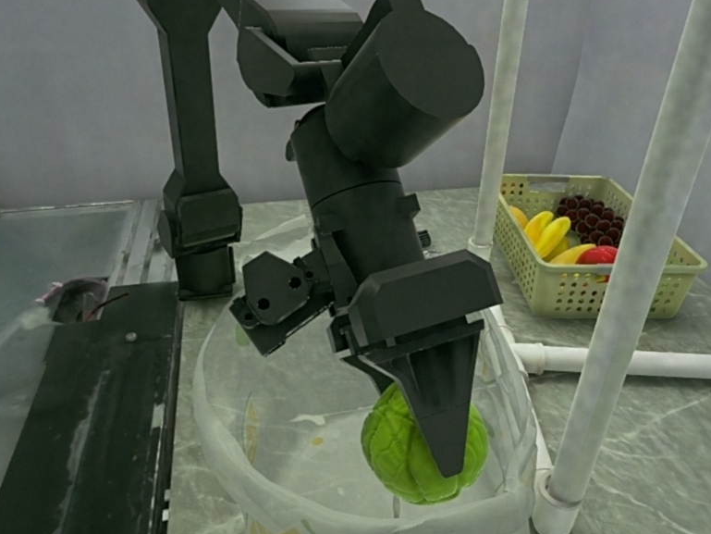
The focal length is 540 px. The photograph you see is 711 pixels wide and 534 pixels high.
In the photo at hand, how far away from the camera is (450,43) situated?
0.811ft

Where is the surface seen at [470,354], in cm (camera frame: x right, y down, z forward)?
(5.6, 4.3, 26.2)

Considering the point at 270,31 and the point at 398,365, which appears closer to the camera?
the point at 398,365

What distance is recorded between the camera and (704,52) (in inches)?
8.90

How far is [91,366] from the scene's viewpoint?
22.73 inches

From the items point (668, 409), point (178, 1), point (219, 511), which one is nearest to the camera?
point (219, 511)

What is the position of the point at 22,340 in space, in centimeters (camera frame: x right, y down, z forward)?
(-36.1, 7.9, 61.6)

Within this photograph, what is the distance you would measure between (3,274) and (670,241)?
0.773m

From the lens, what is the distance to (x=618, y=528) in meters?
0.424

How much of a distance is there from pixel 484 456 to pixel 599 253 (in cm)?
45.5

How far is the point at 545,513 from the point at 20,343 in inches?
21.77

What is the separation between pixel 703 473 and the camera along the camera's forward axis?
18.43 inches

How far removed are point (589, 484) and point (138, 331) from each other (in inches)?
19.24

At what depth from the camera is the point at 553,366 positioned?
0.562 m

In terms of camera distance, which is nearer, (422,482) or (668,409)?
(422,482)

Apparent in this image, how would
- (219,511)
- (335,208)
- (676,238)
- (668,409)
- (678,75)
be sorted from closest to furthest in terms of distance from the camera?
(678,75) → (335,208) → (219,511) → (668,409) → (676,238)

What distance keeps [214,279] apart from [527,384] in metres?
0.386

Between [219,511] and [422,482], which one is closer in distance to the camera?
[422,482]

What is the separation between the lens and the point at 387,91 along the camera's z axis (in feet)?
0.747

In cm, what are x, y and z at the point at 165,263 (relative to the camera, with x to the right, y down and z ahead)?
(-26.0, -0.6, 76.0)

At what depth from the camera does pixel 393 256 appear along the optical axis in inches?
11.40

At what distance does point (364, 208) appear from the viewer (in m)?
0.292

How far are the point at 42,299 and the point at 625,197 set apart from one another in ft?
2.645
